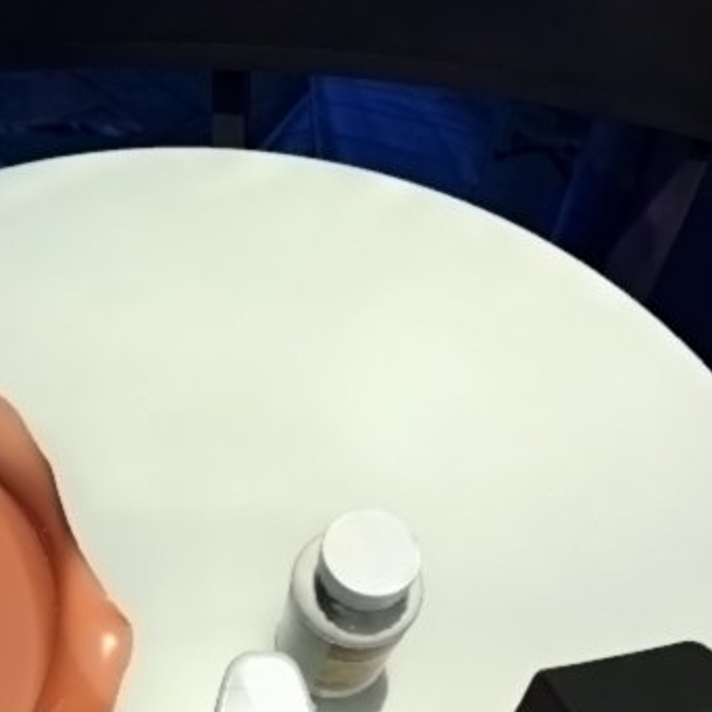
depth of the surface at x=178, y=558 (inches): 13.4
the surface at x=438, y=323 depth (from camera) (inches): 20.5
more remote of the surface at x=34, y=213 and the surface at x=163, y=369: surface at x=34, y=213
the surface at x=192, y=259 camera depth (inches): 20.8
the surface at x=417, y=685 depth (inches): 12.4
